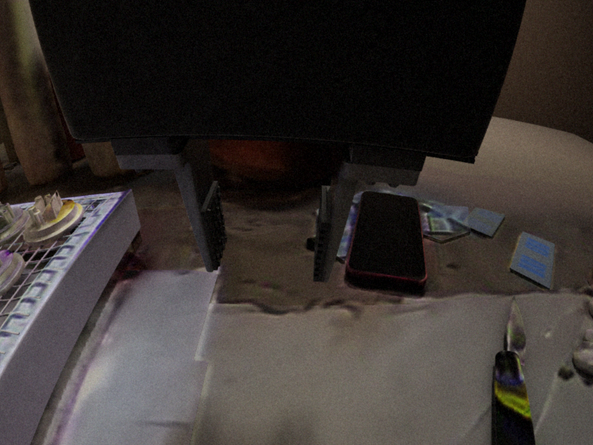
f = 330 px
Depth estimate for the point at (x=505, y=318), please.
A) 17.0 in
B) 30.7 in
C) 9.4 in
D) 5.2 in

C)

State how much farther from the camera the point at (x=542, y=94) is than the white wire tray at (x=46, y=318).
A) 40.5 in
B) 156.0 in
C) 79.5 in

A)

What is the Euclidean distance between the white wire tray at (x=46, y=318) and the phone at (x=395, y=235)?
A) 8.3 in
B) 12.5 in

B)

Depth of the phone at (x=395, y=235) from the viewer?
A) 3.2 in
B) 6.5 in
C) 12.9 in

C)

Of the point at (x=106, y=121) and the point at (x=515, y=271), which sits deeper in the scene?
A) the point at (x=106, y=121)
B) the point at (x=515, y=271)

B)

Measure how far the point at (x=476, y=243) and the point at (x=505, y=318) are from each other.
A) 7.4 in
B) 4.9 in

B)

